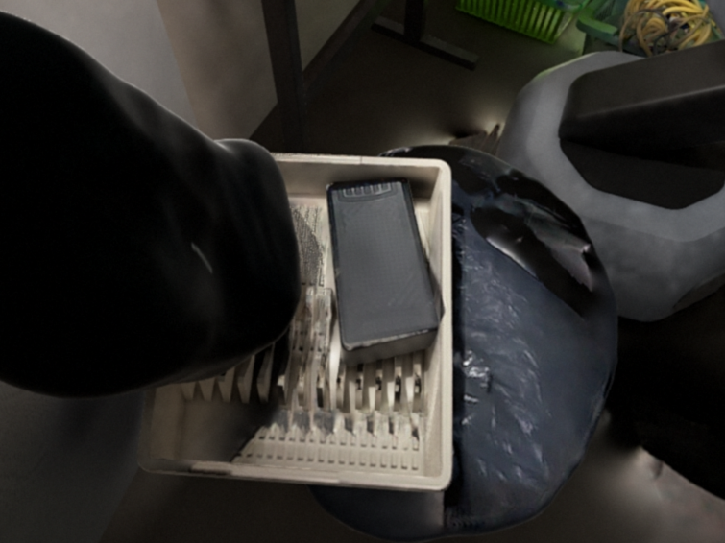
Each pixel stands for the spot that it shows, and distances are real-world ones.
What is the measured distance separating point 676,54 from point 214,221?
0.906 m

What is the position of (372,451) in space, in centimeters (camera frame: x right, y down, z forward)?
(1.2, 23.0, 86.7)

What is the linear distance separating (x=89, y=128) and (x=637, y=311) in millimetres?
1124

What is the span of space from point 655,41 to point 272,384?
1.205m

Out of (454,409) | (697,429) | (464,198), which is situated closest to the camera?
(454,409)

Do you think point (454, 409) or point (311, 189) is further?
point (311, 189)

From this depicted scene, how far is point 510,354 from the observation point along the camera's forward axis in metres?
0.938

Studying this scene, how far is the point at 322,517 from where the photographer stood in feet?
4.161

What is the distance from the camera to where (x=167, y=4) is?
1181 millimetres

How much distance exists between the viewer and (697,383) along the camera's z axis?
1.389 metres

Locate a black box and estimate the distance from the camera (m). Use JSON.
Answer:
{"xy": [402, 299], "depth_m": 0.886}

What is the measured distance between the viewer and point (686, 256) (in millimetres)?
1225

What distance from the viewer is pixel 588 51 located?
1703mm

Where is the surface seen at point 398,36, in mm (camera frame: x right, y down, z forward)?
(95, -628, 1815)

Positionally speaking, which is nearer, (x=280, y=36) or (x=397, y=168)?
(x=397, y=168)

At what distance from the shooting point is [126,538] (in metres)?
1.251

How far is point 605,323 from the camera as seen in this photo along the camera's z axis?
0.978m

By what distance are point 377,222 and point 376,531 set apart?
0.411 metres
